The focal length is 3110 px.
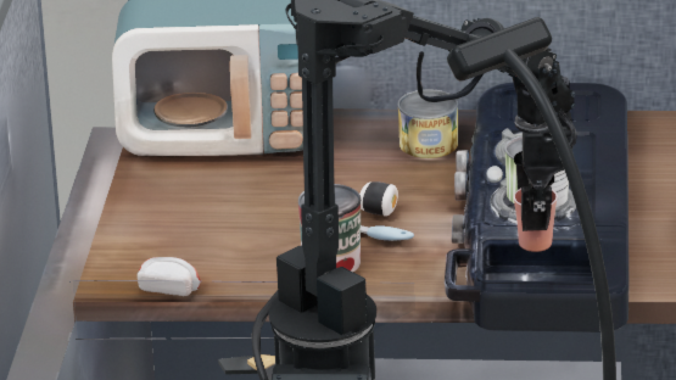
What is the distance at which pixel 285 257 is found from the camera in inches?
112.77

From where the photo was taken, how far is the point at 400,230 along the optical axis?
317.5 centimetres

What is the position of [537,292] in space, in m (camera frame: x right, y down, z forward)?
(0.193, 0.099, 3.006)

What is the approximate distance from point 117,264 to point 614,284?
0.514 meters

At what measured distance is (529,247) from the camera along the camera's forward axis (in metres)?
3.036

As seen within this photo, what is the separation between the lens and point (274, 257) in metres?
3.164

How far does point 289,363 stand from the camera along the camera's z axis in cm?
286.4

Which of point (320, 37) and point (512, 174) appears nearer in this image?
point (320, 37)

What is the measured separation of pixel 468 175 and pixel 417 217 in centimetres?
10.1

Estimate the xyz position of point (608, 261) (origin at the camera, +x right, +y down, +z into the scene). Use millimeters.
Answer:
(264, 70, 3049)

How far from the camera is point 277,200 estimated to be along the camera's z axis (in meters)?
3.266

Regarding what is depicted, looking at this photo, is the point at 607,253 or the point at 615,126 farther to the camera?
the point at 615,126

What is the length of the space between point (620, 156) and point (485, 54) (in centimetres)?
55.3

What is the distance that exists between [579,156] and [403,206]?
0.189 m

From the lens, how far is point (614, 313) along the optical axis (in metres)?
3.012

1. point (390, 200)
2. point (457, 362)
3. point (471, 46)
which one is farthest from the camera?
point (390, 200)

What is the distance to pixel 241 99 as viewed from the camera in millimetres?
3292

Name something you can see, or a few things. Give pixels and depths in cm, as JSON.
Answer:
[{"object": "brown plate", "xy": [189, 110], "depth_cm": 338.4}]
